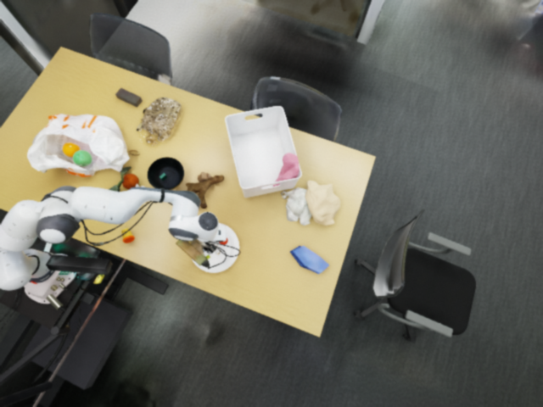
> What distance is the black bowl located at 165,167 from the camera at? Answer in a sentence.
The depth of the black bowl located at 165,167 is 1.61 metres.
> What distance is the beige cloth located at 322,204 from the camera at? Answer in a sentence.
Seen from the camera, the beige cloth located at 322,204 lies at a depth of 1.51 metres.
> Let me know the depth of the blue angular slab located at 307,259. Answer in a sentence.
In camera coordinates, the blue angular slab located at 307,259 has a depth of 1.49 metres.
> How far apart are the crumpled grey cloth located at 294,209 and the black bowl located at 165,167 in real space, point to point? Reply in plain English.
Straight-line distance, the crumpled grey cloth located at 294,209 to the black bowl located at 165,167: 0.66 metres.
